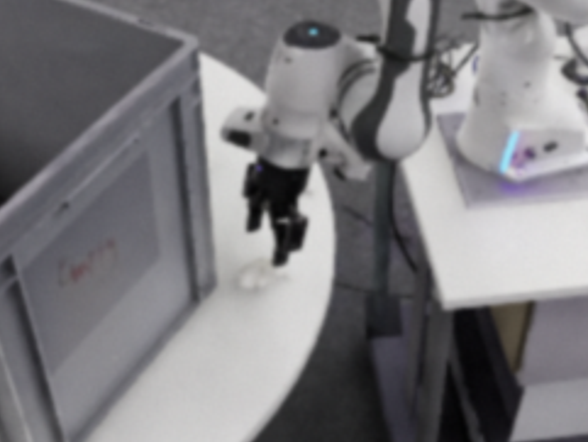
What's the z-distance of the point at [150, 199] from the camera?
Options: 1.2 metres | 0.6 metres | 0.3 metres | 0.1 metres
1.2 metres
Depth-wise, the point at [337, 69] or the point at [503, 206]: which comes first?
Options: the point at [503, 206] | the point at [337, 69]
the point at [337, 69]
distance camera the point at [150, 286]
Options: 8.9 metres | 4.7 metres | 2.5 metres | 1.3 metres
1.3 metres
